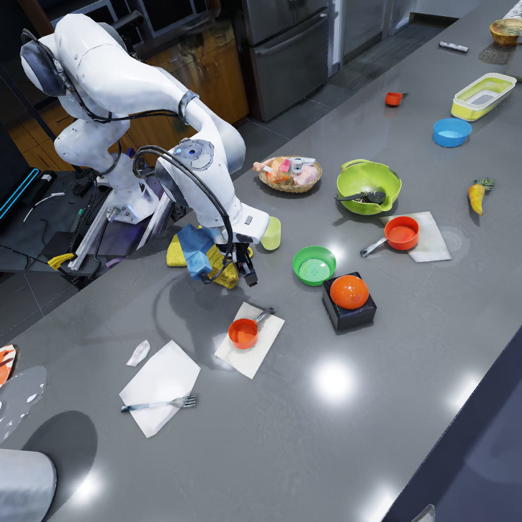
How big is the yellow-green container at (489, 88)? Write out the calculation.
True size ≈ 25.2 cm
Opposite edges: (453, 115), (511, 77)
Apparent size = √((511 - 453)² + (115 - 77)²) = 69 px
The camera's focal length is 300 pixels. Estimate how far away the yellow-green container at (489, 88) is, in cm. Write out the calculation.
Depth = focal length · true size / apparent size = 300 · 25.2 / 69 = 109.6 cm
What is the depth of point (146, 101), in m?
0.599
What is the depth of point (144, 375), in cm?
78.5
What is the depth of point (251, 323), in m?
0.797
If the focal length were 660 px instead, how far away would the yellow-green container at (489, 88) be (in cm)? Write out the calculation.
Depth = focal length · true size / apparent size = 660 · 25.2 / 69 = 241.0 cm
